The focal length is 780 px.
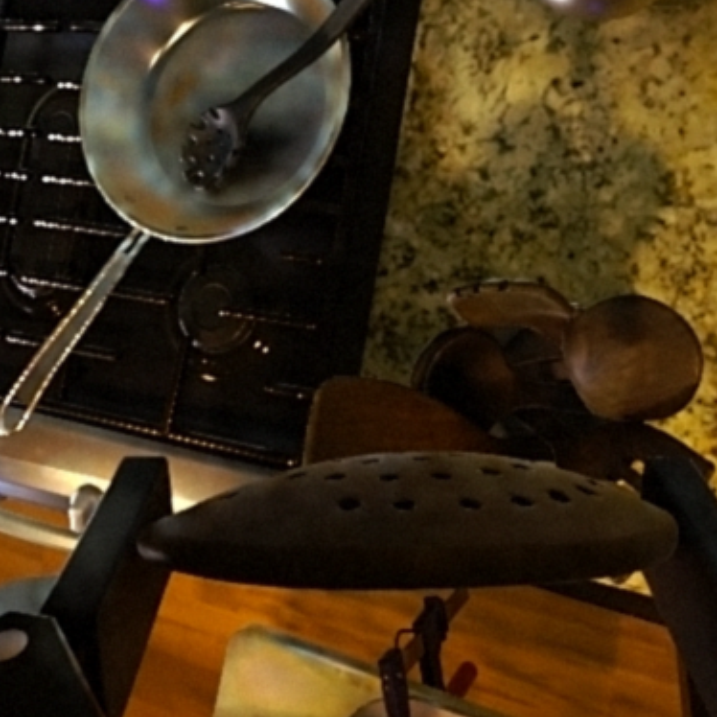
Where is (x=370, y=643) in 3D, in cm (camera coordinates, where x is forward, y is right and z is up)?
(164.6, 2.6, -55.9)

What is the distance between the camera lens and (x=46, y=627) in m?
0.09

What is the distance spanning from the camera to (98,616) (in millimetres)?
101

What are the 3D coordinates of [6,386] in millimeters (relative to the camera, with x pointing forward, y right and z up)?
(843, -372, -25)

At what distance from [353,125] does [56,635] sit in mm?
679

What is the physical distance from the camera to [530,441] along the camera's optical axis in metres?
0.53

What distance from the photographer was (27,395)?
26.57 inches

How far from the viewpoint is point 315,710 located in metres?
0.77

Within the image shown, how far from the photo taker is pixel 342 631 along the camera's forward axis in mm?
1667

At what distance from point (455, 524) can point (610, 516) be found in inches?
0.91

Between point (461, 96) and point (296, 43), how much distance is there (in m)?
0.16

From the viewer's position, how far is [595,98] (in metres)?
0.63

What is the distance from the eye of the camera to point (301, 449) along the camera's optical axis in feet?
2.38
